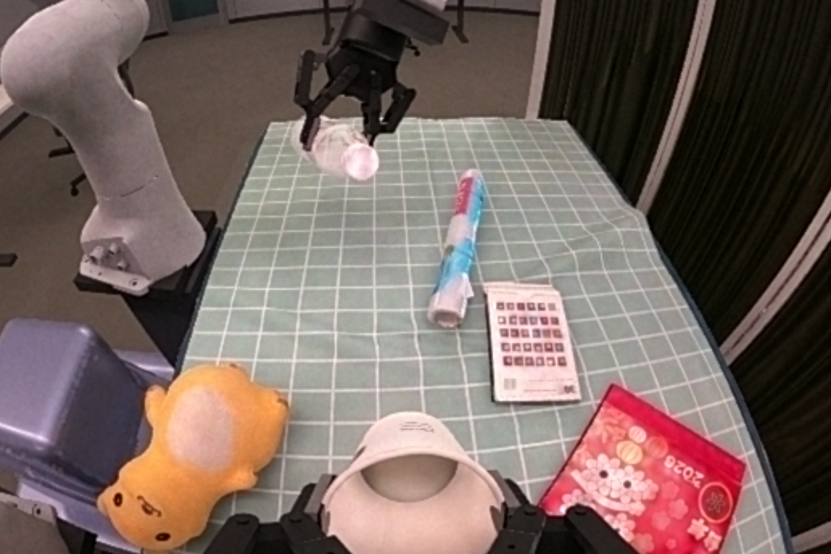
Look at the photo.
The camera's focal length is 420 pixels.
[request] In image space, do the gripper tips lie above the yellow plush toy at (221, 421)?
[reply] no
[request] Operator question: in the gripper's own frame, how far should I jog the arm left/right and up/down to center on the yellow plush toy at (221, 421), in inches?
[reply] 5.7 left and 0.9 down
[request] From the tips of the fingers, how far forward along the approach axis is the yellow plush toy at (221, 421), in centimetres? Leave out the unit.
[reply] 13.5
